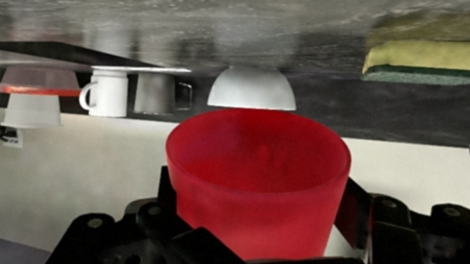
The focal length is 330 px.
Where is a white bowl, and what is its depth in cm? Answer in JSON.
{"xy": [235, 94], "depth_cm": 39.8}
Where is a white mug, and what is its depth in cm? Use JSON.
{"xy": [115, 95], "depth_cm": 67.4}
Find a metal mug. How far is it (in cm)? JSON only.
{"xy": [150, 96], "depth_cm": 63.4}
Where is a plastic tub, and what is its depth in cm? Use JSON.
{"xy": [56, 80], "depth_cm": 69.3}
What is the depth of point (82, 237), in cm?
9.8
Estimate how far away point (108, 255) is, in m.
0.103
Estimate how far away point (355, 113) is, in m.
0.604
